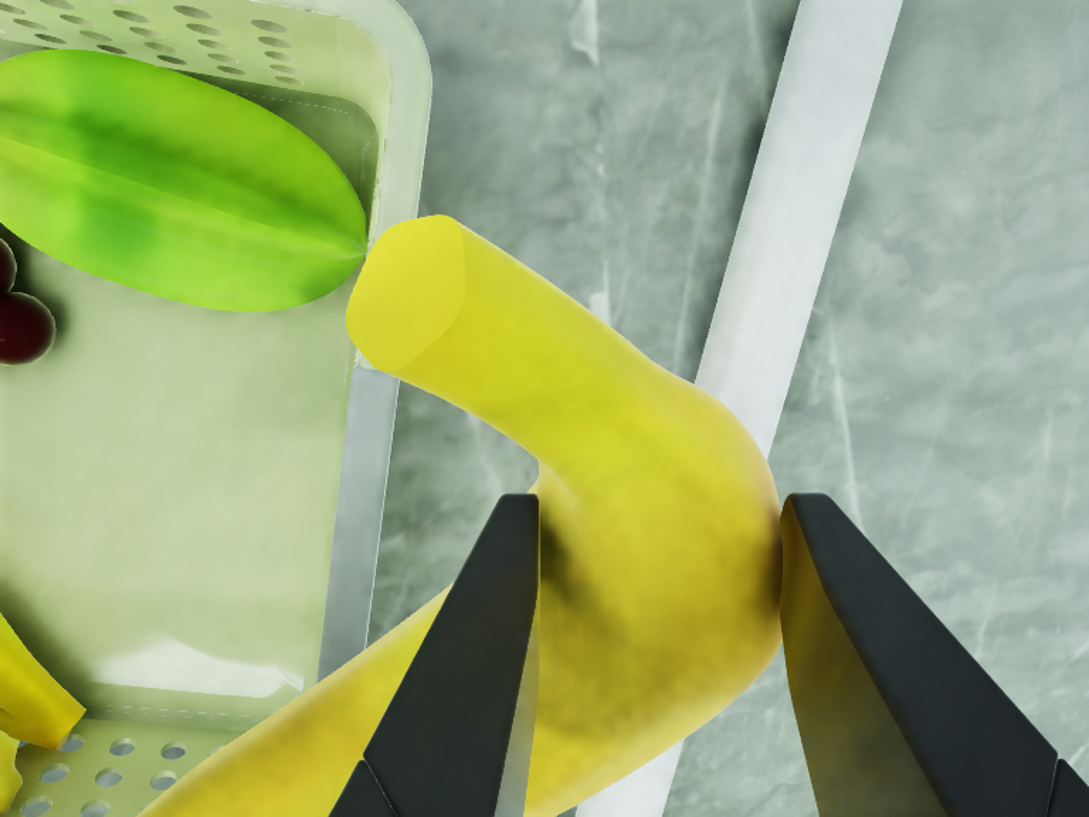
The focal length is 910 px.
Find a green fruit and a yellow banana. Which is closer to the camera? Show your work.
Green fruit: pixel (193, 221), depth ≈ 20.6 cm
Yellow banana: pixel (672, 579), depth ≈ 8.9 cm
Depths: 8.9 < 20.6
Closer to the camera: yellow banana
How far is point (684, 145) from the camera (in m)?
0.257
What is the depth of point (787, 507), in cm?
9.6
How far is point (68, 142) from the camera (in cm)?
19.6
